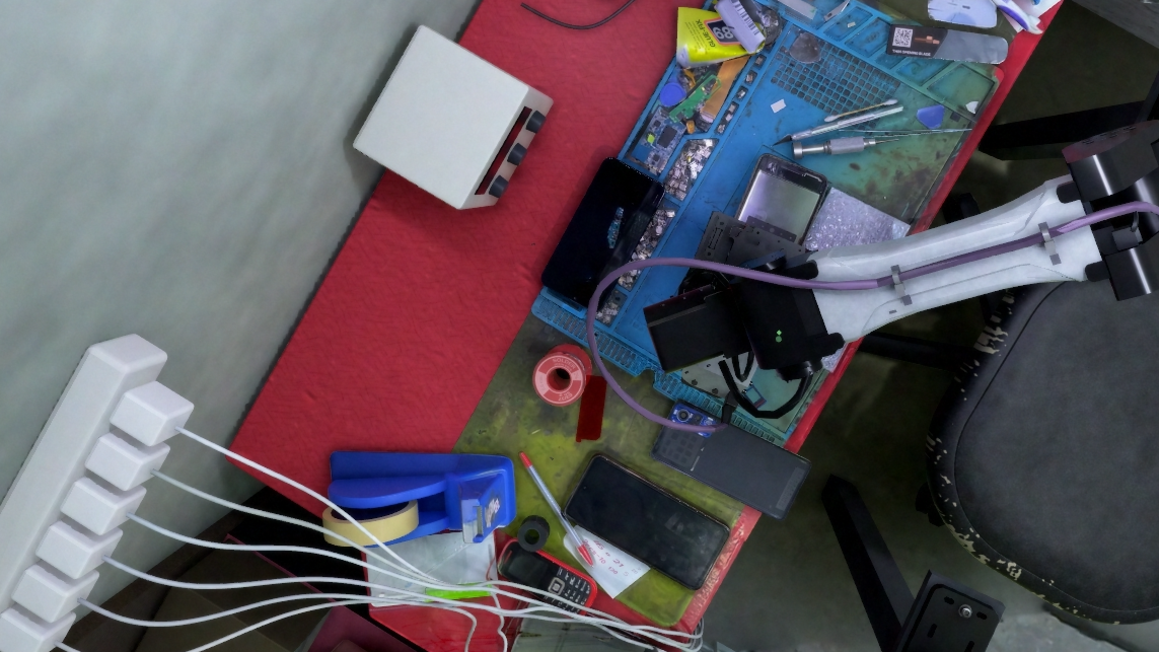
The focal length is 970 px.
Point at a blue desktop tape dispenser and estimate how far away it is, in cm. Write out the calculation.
Position in the image: (451, 504)
Opposite edges: (328, 496), (516, 501)
Size in pixels = √((516 - 328)² + (501 - 496)²) = 188 px
Real size ≈ 19.0 cm
Distance from the camera = focal length × real size / size in pixels = 970 × 19.0 / 188 = 98.0 cm
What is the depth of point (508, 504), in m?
1.01
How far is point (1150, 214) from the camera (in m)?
0.63
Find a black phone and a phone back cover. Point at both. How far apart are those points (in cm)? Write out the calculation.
Black phone: pixel (697, 538), depth ≈ 100.2 cm
Phone back cover: pixel (764, 476), depth ≈ 100.5 cm
Gap across the image ≈ 9.5 cm
Depth gap = 100.5 - 100.2 = 0.3 cm
Total distance = √(gap across the image² + depth gap²) = √(9.5² + 0.3²) = 9.5 cm
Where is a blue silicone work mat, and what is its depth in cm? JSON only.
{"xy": [870, 79], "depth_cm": 99.3}
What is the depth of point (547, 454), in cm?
102.6
